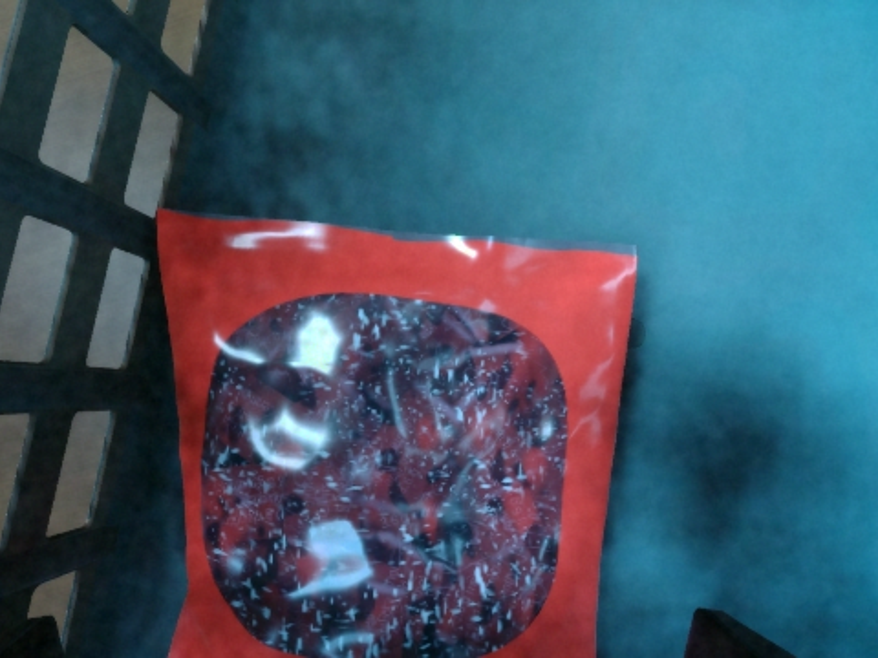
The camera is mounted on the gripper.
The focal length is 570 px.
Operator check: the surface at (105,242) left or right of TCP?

Left.

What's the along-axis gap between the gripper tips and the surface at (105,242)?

4.8 centimetres.

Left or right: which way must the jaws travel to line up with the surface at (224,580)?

Left.

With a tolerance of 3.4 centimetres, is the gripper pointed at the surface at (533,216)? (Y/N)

N.

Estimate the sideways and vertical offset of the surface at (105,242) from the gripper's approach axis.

Left: 5.7 centimetres, up: 6.1 centimetres.

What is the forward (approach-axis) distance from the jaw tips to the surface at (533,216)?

7.5 centimetres.

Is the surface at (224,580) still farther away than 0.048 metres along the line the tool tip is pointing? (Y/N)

N.

